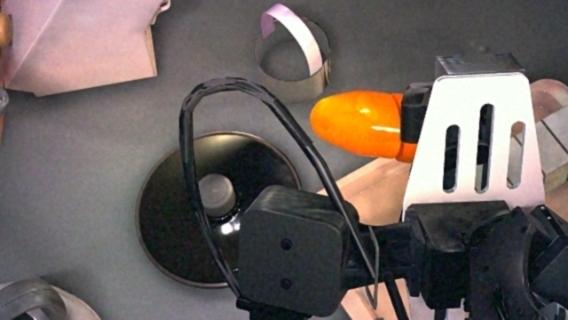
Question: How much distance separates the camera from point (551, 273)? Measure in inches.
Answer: 21.0

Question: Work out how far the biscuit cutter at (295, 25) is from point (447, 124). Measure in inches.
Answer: 13.8

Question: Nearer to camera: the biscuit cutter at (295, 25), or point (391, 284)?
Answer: point (391, 284)

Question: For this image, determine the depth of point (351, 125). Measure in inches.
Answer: 27.6

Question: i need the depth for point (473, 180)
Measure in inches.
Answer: 23.7

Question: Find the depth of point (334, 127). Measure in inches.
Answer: 27.8

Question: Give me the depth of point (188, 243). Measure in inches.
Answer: 36.1

